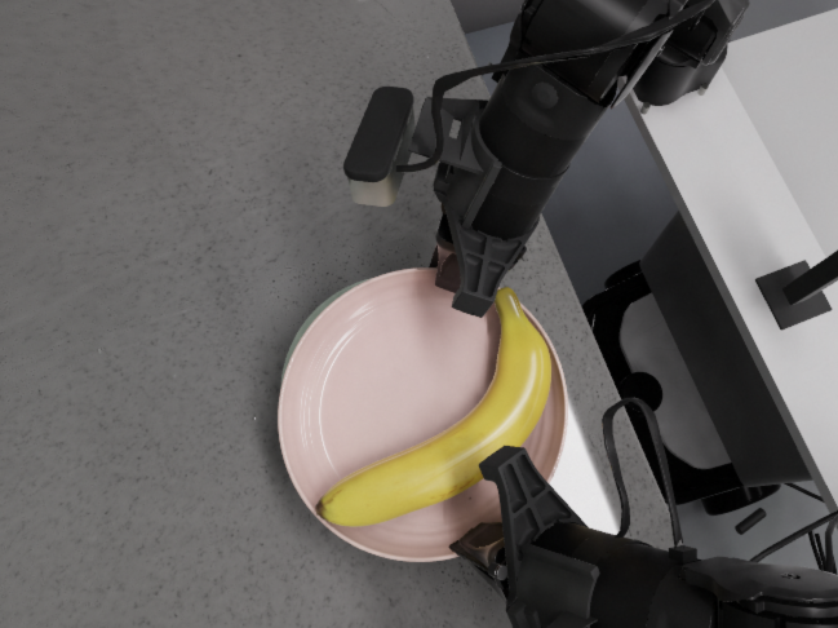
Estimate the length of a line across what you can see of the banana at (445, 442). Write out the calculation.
True size ≈ 15.5 cm
Edges: (377, 523), (538, 333)
Size in pixels = √((538 - 377)² + (523 - 333)²) = 249 px
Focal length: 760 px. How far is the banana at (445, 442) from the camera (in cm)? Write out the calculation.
Depth = focal length · true size / size in pixels = 760 · 15.5 / 249 = 47.3 cm
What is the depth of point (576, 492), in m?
0.60
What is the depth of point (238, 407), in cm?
60.9
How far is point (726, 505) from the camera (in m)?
1.28
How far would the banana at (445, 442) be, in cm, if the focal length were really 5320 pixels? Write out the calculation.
Depth = focal length · true size / size in pixels = 5320 · 15.5 / 249 = 331.2 cm
